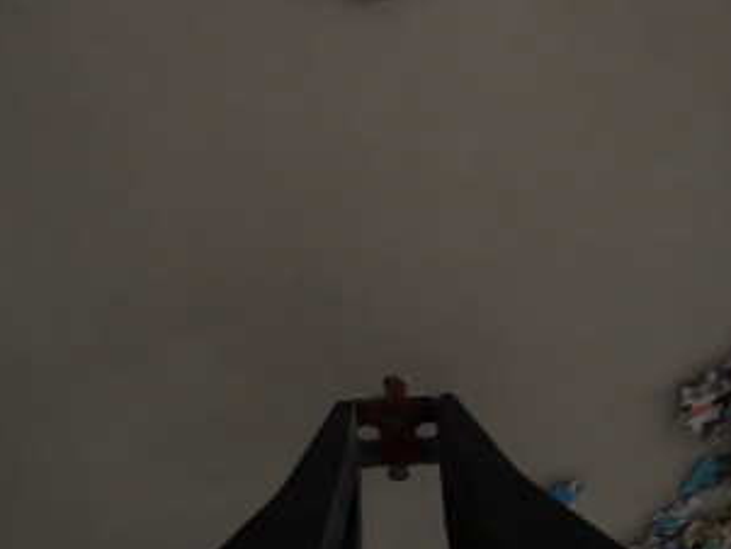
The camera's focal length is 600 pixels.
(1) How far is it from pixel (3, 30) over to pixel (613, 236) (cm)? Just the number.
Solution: 14.7
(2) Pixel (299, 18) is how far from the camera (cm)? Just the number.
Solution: 10.7
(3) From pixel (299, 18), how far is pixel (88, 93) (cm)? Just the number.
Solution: 4.8
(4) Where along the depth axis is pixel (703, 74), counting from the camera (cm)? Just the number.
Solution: 11.2
